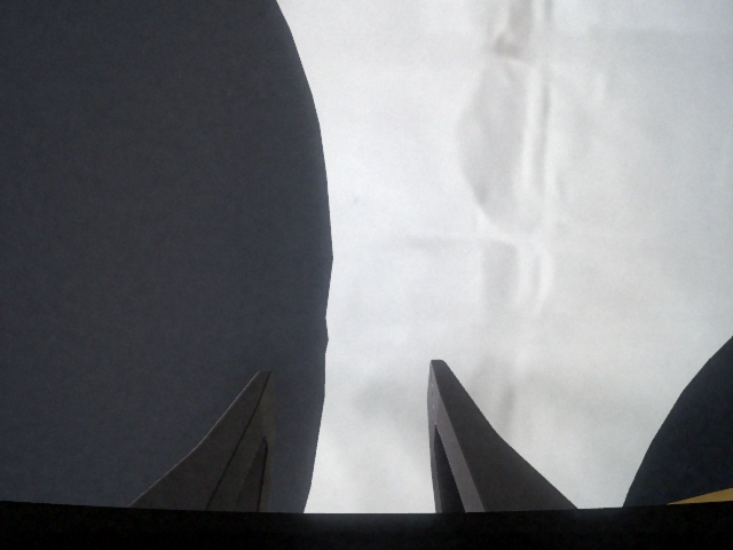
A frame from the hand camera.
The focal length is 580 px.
Q1. Based on this photo, what's the distance between the point at x=325, y=296 and the point at x=552, y=22 in cm? Leave out the unit.
A1. 8.8

Q2. Work out how far the point at x=386, y=303 is from the camera's viewpoint. (in cm) Leave out the unit.
A2. 15.2

Q3. From the viewpoint of this shot, is the point at x=479, y=134 under 6.7 cm away? True or false?
A3. False

Q4. Tell me how far into the scene the point at x=686, y=454 sits, measured from the camera. (in cm) Leave out the unit.
A4. 16.2

Q5. Any idea how far the point at x=479, y=134 is from the point at x=48, y=251 in cm? Leave out the unit.
A5. 11.6

Q6. is the point at x=48, y=251 further away than 10 cm from cam
True or false?
A6. True

